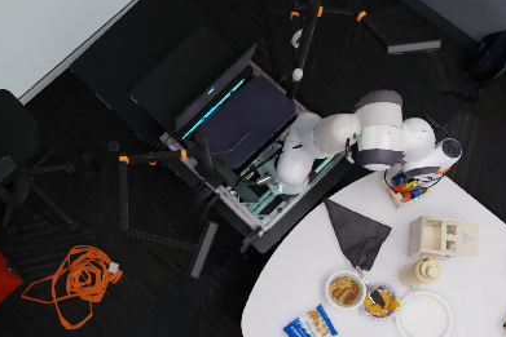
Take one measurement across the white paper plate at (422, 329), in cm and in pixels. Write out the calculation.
True size ≈ 22.2 cm
Edges: (395, 318), (454, 318)
Size in pixels = 454 − 395 = 59 px
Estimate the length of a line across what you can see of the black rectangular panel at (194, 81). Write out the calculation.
True size ≈ 42.4 cm
Edges: (154, 120), (230, 47)
Size in pixels = √((230 − 154)² + (120 − 47)²) = 105 px
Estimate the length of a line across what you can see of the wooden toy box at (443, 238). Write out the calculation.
True size ≈ 16.8 cm
Edges: (441, 260), (445, 218)
Size in pixels = √((445 − 441)² + (260 − 218)²) = 42 px
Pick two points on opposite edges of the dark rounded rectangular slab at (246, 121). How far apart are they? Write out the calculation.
True size ≈ 22.1 cm
Edges: (227, 101), (266, 141)
Size in pixels = √((266 − 227)² + (141 − 101)²) = 56 px
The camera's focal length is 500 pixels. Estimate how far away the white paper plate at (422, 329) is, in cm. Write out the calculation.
Depth = focal length × true size / size in pixels = 500 × 22.2 / 59 = 188.1 cm
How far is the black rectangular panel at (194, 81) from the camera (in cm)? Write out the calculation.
Depth = focal length × true size / size in pixels = 500 × 42.4 / 105 = 201.9 cm
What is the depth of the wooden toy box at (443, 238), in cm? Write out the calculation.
Depth = focal length × true size / size in pixels = 500 × 16.8 / 42 = 200.0 cm
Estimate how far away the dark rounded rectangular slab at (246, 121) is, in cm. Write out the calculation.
Depth = focal length × true size / size in pixels = 500 × 22.1 / 56 = 197.3 cm
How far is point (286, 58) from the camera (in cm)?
302.3
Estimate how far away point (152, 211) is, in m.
2.926
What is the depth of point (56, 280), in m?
2.904
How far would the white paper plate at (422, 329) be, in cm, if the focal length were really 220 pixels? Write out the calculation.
Depth = focal length × true size / size in pixels = 220 × 22.2 / 59 = 82.8 cm
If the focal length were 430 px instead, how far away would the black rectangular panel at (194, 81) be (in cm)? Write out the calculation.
Depth = focal length × true size / size in pixels = 430 × 42.4 / 105 = 173.6 cm
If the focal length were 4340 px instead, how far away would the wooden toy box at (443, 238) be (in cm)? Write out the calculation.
Depth = focal length × true size / size in pixels = 4340 × 16.8 / 42 = 1736.0 cm
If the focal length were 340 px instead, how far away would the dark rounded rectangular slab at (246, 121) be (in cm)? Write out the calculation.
Depth = focal length × true size / size in pixels = 340 × 22.1 / 56 = 134.2 cm
